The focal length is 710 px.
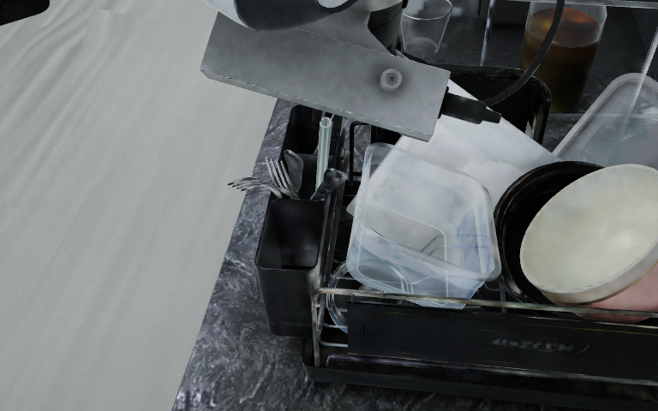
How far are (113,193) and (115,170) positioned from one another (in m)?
0.109

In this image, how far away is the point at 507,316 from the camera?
2.035ft

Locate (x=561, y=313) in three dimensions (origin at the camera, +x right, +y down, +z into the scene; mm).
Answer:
(231, 108, 704)

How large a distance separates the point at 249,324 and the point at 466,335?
266 mm

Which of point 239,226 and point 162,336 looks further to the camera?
point 162,336

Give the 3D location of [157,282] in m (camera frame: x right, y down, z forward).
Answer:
(-0.478, 0.216, 1.971)

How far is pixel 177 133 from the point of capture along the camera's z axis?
2.462 metres

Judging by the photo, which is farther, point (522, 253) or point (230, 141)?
point (230, 141)

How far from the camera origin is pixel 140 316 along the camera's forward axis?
1.887m

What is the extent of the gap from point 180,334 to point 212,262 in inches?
10.08

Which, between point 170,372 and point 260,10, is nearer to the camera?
point 260,10

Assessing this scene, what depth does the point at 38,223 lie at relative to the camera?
214.4 centimetres

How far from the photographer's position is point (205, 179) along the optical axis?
2.285m

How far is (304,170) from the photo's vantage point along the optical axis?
0.791 metres

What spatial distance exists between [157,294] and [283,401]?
1282mm

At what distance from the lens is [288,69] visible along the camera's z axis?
0.384 metres

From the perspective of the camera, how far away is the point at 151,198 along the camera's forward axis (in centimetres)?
222.2
